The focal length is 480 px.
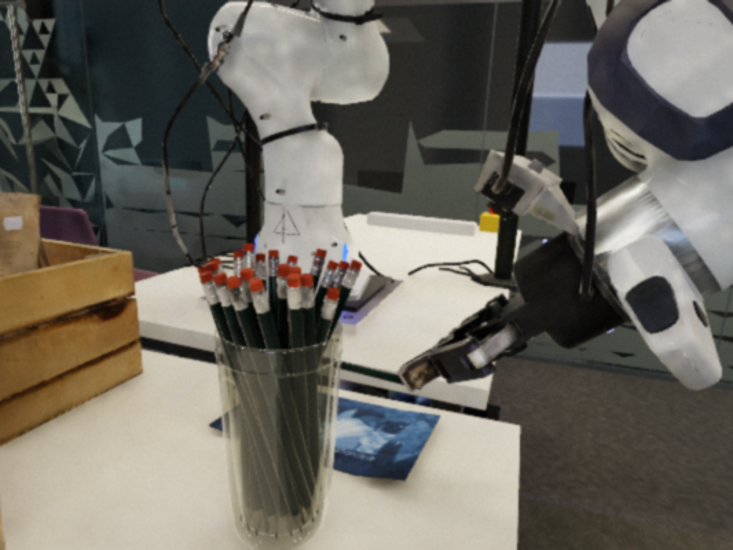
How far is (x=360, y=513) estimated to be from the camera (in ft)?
1.125

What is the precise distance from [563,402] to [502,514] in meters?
1.856

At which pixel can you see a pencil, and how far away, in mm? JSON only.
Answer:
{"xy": [343, 366], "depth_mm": 430}

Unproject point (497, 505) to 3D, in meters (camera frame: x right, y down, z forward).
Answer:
(0.098, 0.172, 0.357)

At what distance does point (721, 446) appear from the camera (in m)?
1.749

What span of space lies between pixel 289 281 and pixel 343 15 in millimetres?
473

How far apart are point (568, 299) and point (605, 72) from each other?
0.138 meters

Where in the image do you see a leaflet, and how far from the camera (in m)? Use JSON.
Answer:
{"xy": [377, 448], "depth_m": 0.412}

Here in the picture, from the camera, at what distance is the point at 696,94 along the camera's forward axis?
254 mm

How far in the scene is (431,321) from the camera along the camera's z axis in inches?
27.64

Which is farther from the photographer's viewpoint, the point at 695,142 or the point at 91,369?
the point at 91,369

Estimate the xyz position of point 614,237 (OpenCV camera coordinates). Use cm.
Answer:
(14.9, -2.3, 28.7)

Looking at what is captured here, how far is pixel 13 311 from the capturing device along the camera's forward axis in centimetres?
39.4

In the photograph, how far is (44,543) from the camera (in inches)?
12.02

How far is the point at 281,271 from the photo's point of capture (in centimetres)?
25.6

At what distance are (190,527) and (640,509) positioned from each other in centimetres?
151.8

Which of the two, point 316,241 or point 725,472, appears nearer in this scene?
point 316,241

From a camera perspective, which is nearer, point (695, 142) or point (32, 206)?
point (695, 142)

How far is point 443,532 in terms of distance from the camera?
1.079 feet
